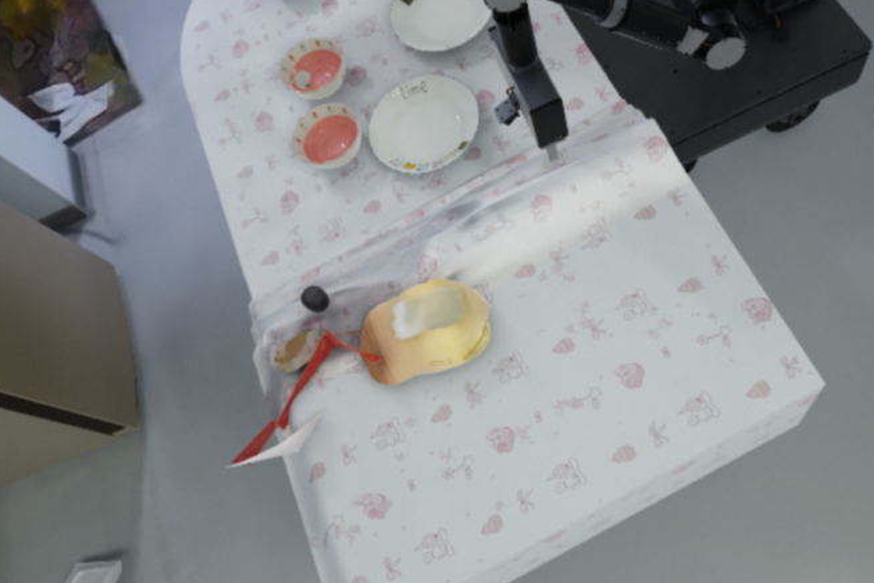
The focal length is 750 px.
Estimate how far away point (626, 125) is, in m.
1.205
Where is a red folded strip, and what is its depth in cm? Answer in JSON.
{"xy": [313, 363], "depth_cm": 111.8}
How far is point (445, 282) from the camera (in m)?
1.082
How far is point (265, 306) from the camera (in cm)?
126.7
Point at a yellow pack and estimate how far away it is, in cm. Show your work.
Location: (412, 360)
Endpoints: (410, 288), (438, 371)
Size in pixels = √((438 − 410)² + (371 − 288)²) = 88 px
Actual size ≈ 12.8 cm
Distance from the camera = focal length × actual size ÷ size in pixels = 750 × 12.8 ÷ 88 = 109.1 cm
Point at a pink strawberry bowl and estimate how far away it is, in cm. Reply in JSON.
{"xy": [330, 125], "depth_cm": 136.8}
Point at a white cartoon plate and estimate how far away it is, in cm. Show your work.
Location: (422, 135)
Endpoints: (376, 156), (471, 92)
Size in pixels = √((471 − 376)² + (156 − 92)²) = 115 px
Actual size ≈ 20.3 cm
Distance from the camera = focal length × actual size ÷ size in pixels = 750 × 20.3 ÷ 115 = 132.4 cm
